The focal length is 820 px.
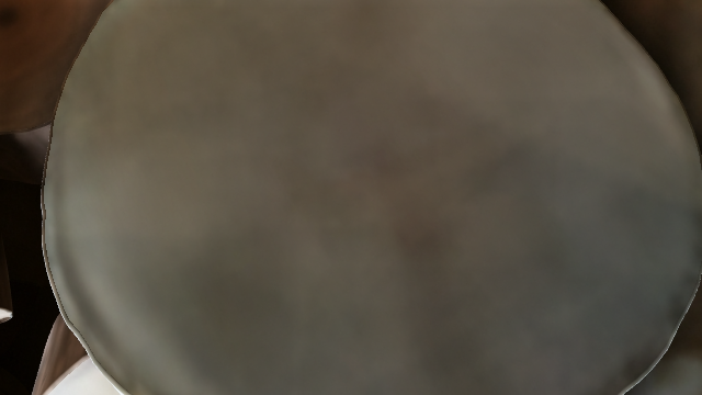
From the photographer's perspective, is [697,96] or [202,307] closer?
[202,307]

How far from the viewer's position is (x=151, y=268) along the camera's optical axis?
0.287 ft

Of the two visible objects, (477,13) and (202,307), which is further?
(477,13)

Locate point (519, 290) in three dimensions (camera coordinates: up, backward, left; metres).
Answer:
(-0.010, -0.087, -0.018)

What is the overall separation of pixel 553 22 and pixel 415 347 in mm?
48

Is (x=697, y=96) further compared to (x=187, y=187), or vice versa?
(x=697, y=96)

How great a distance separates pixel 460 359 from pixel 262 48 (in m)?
0.046

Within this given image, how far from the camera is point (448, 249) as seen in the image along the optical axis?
3.53 inches

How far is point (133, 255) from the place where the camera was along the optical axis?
0.088m

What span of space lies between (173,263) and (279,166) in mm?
16

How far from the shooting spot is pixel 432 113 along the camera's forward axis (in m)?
0.098

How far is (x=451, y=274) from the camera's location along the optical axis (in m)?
0.088

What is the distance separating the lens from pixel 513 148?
0.096 meters

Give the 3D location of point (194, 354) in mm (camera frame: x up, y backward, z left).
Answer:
(-16, -83, 16)

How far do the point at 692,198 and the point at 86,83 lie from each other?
7.3cm

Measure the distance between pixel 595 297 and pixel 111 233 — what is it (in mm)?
53

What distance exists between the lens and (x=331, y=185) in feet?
0.306

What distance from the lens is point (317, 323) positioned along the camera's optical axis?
8.5 centimetres

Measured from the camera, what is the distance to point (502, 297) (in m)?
0.087

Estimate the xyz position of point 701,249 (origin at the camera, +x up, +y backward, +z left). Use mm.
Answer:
(-6, -90, -39)

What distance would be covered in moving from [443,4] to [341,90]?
0.064ft
